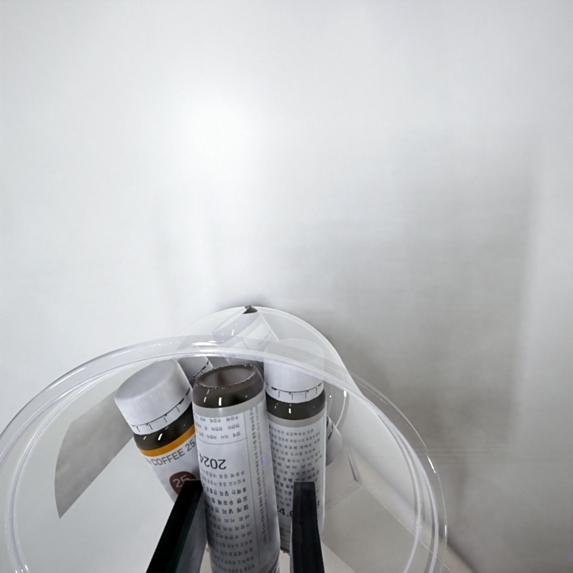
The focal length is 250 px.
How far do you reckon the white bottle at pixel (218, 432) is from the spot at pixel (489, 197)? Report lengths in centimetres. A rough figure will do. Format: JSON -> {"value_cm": 15}
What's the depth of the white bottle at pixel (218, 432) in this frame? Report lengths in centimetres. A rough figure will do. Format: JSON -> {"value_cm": 7}
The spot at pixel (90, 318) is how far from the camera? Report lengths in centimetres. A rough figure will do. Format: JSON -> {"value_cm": 13}
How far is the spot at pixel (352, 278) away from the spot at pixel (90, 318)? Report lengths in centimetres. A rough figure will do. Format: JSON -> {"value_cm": 13}
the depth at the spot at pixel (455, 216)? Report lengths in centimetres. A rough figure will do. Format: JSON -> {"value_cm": 12}
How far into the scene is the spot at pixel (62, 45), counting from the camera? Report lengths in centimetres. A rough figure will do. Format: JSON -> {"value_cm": 11}
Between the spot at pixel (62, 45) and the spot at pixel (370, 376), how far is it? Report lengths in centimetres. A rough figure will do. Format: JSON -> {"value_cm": 20}
